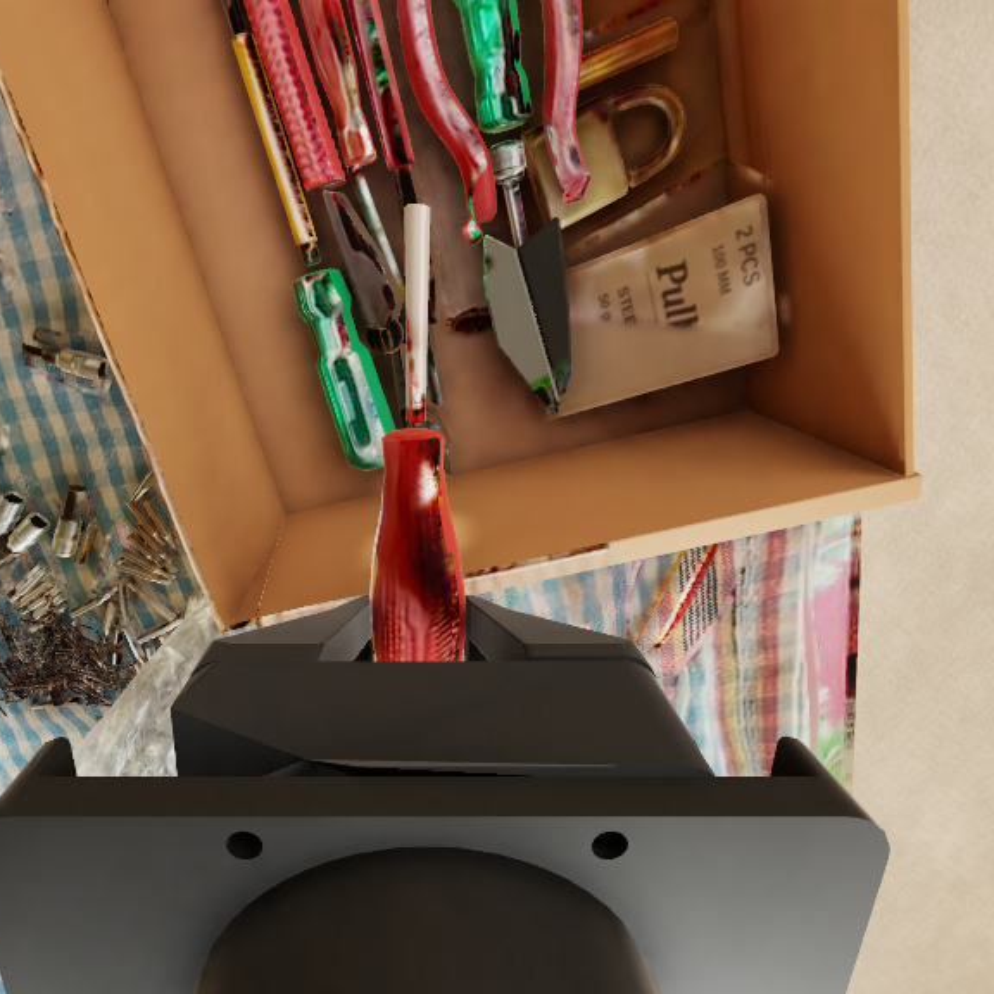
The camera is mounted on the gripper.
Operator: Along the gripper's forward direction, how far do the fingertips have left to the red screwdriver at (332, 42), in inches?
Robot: 3.7
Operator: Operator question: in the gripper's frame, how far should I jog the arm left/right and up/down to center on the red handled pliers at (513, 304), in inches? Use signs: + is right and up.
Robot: [1.4, 3.3]
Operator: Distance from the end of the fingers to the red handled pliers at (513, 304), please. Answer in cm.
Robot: 12.6
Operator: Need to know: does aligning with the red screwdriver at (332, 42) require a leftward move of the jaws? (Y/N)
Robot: Y
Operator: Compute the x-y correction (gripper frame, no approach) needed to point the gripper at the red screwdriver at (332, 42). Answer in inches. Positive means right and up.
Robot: [-1.2, 6.7]
